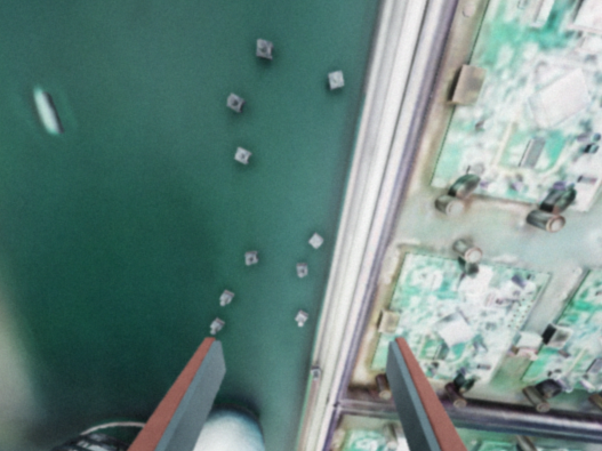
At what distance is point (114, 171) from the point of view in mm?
143

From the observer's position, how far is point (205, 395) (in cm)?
9.6

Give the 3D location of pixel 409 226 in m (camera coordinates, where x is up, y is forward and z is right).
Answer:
(-0.002, 0.144, 0.067)

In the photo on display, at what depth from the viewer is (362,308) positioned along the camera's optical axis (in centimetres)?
15.0

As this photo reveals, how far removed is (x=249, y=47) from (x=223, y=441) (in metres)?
0.225

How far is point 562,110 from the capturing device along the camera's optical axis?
4.43 inches

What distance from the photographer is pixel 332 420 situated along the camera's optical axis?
0.182 m

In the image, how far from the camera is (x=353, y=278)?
5.79 inches

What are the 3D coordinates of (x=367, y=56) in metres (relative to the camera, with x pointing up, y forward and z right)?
(0.078, 0.117, 0.032)

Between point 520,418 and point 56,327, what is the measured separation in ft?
1.158

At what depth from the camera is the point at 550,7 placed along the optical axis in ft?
0.348

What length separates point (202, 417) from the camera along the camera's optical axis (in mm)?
94

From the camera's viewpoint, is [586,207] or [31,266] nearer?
[586,207]

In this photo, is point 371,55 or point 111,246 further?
point 111,246

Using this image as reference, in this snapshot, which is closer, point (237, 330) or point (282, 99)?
point (282, 99)

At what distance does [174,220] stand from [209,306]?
0.198 ft

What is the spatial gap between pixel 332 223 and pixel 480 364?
161mm

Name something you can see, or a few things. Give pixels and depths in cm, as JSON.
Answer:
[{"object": "green circuit board", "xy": [572, 351], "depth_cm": 16.0}, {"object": "silver conveyor rails", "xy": [407, 43], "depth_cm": 11.1}]
